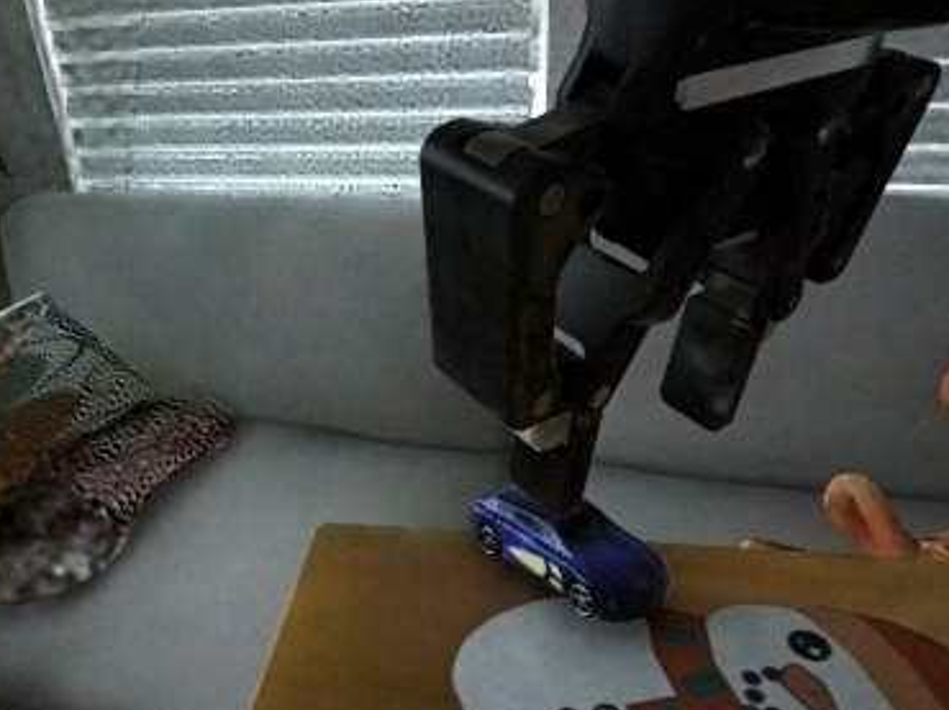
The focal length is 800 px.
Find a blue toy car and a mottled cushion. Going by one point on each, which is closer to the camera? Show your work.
Blue toy car: at (619, 560), depth ≈ 24.5 cm
Mottled cushion: at (29, 521), depth ≈ 102.9 cm
Compare the depths: 24.5 < 102.9
Closer to the camera: blue toy car
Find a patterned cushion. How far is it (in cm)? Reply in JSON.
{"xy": [24, 375], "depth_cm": 115.7}
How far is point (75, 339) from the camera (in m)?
1.25
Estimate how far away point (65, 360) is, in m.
1.21
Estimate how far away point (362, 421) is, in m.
1.26
